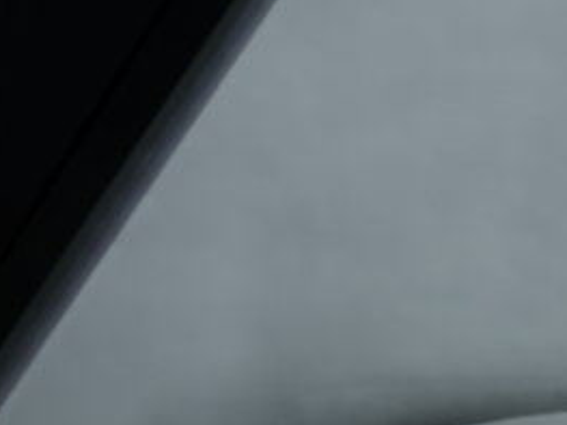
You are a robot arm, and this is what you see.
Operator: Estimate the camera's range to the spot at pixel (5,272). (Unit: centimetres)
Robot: 104.1 cm
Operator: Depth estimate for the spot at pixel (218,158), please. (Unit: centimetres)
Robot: 15.4 cm
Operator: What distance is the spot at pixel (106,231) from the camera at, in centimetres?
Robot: 15.6 cm
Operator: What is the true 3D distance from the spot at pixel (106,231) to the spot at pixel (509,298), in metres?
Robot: 0.041 m
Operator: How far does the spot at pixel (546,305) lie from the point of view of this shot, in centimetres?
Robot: 15.4 cm
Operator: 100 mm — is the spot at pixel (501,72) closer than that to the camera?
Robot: no
